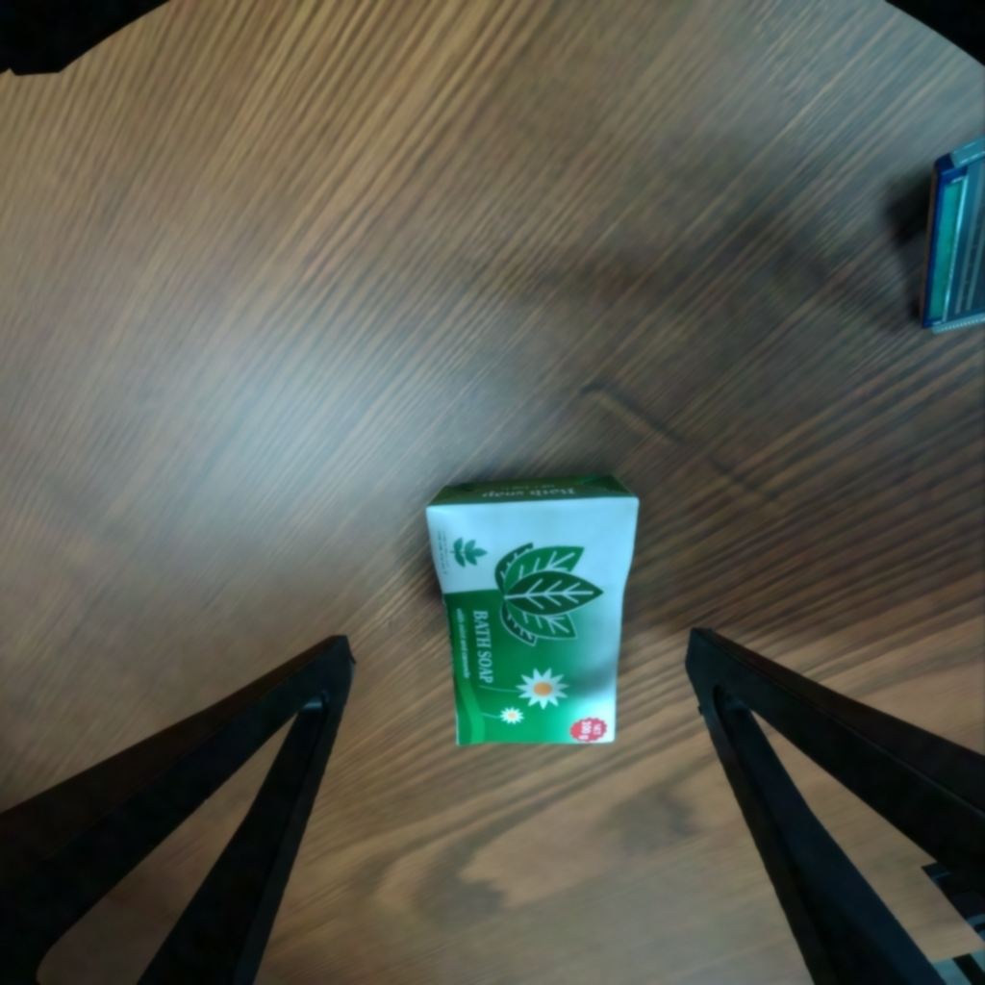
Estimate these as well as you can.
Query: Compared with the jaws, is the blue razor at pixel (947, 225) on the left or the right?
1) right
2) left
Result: 1) right
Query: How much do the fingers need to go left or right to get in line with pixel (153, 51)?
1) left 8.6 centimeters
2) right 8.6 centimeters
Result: 1) left 8.6 centimeters
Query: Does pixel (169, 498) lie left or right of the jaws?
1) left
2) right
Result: 1) left
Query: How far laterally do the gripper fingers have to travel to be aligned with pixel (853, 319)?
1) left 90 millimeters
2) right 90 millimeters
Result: 2) right 90 millimeters
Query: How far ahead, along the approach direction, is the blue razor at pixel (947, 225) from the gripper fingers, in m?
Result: 0.011 meters.
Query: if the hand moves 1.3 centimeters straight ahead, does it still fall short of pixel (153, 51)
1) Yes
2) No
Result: 1) Yes
